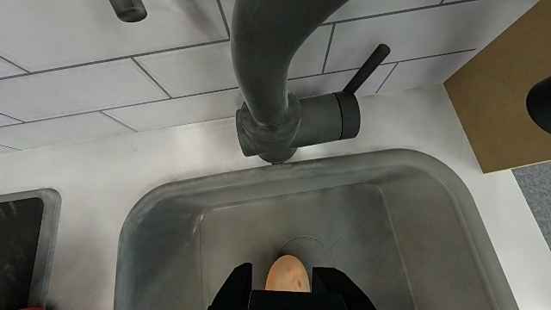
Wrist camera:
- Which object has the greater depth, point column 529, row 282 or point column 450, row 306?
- Point column 450, row 306
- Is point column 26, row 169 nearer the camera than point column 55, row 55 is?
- Nope
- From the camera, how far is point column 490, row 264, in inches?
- 4.9 inches
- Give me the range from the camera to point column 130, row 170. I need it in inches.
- 6.3 inches
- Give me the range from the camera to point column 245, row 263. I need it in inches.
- 5.0 inches
